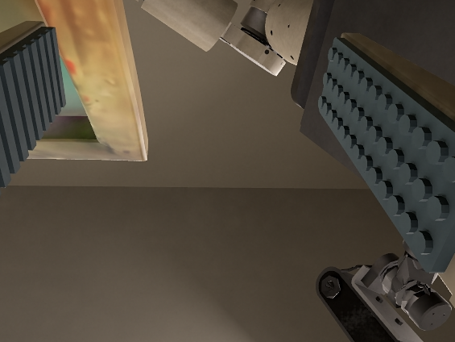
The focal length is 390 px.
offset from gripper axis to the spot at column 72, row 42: left 0.061 m and down 0.021 m
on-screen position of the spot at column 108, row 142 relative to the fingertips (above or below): below
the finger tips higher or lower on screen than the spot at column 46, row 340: higher
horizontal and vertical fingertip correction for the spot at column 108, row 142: left 0.067 m and down 0.115 m
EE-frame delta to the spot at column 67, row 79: left 0.087 m, down 0.060 m and forward 0.154 m
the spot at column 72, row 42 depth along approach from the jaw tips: 0.098 m
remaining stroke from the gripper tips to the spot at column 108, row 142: 0.164 m
